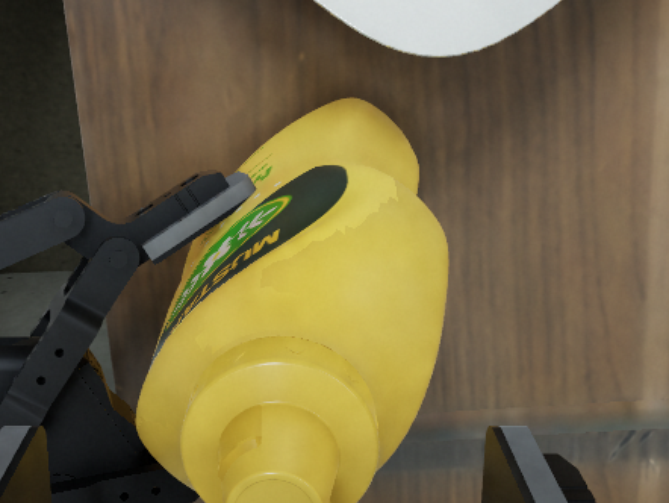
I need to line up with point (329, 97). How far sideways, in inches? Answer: I'd say 0.8 inches right.
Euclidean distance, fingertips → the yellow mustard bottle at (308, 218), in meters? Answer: approx 0.060 meters
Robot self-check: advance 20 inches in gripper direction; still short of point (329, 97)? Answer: No.
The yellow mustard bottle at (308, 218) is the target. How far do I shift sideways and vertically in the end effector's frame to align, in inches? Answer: Move the gripper 0.3 inches right and 1.3 inches up.
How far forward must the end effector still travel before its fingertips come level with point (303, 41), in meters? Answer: Approx. 0.179 meters.
